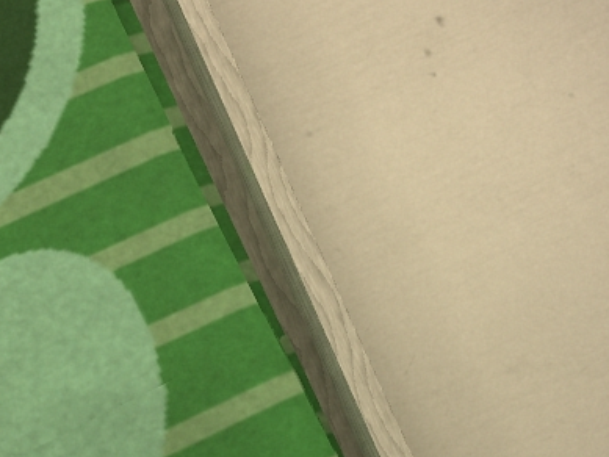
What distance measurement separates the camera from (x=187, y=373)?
659mm

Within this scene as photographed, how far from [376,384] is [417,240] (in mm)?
69

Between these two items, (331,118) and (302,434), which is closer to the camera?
(302,434)

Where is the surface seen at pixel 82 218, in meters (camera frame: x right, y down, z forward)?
(-0.063, -0.003, 0.673)

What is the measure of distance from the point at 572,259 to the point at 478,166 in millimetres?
39

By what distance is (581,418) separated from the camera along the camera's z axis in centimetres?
68.0

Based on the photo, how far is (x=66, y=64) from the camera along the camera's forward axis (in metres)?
0.689

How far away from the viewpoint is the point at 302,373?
26.48 inches

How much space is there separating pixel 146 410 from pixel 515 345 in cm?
11.0

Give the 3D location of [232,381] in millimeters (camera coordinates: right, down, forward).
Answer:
(-20, 42, 659)

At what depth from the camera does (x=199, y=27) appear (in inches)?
26.70

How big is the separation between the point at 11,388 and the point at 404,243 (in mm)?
124

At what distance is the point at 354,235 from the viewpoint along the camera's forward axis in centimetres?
69.9

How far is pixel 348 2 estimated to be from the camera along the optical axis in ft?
2.375

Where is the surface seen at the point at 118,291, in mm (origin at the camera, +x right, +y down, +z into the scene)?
(-52, 18, 666)

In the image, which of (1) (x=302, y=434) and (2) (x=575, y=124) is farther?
(2) (x=575, y=124)

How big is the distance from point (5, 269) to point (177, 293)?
0.161 feet

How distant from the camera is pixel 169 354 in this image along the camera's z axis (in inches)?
25.98

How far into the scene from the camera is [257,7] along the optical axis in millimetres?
724

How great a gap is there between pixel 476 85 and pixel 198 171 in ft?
0.292
